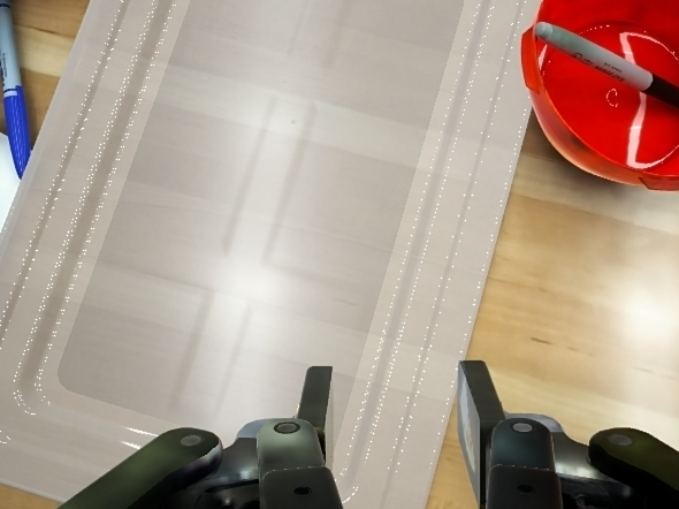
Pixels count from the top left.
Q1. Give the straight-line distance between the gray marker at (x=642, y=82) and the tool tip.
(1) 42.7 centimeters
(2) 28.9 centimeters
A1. (2) 28.9 centimeters

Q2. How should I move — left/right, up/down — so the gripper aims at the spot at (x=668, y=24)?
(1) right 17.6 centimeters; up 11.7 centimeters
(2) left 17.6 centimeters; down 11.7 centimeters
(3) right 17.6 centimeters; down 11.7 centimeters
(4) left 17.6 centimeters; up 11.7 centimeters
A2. (1) right 17.6 centimeters; up 11.7 centimeters

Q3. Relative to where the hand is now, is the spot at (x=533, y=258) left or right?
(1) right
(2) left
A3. (1) right

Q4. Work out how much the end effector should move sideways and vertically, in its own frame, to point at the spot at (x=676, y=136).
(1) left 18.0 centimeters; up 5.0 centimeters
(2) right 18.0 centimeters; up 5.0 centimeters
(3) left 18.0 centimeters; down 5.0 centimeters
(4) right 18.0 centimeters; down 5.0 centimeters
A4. (2) right 18.0 centimeters; up 5.0 centimeters

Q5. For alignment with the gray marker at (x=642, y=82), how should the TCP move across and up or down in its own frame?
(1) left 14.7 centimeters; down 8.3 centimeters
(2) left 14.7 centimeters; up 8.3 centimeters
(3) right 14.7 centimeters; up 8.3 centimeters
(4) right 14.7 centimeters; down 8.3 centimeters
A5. (3) right 14.7 centimeters; up 8.3 centimeters

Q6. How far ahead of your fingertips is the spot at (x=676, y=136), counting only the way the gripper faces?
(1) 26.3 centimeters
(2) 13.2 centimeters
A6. (1) 26.3 centimeters

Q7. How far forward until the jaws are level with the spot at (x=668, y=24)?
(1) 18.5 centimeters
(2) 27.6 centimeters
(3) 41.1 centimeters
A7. (2) 27.6 centimeters

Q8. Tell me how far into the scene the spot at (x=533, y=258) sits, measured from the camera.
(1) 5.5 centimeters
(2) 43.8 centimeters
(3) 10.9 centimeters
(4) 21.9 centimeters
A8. (2) 43.8 centimeters

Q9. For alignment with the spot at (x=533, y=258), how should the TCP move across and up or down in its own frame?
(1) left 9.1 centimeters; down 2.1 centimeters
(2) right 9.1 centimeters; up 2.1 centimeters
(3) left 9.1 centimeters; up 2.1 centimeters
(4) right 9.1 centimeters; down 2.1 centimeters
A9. (4) right 9.1 centimeters; down 2.1 centimeters

